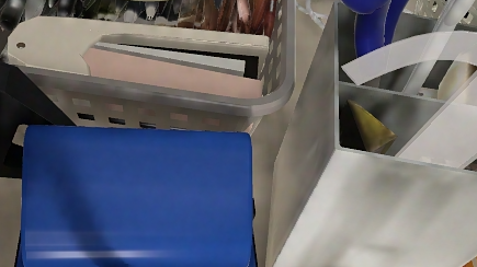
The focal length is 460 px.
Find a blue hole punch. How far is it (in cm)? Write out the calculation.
Location: (126, 198)
Edges: (21, 216), (253, 224)
Span in pixels = √((253 - 21)² + (224 - 216)²) = 232 px
Real span ≈ 10.4 cm
Distance = focal length · real span / span in pixels = 460 · 10.4 / 232 = 20.6 cm
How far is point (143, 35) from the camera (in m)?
0.276
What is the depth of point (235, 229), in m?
0.214
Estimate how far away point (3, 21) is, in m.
0.295
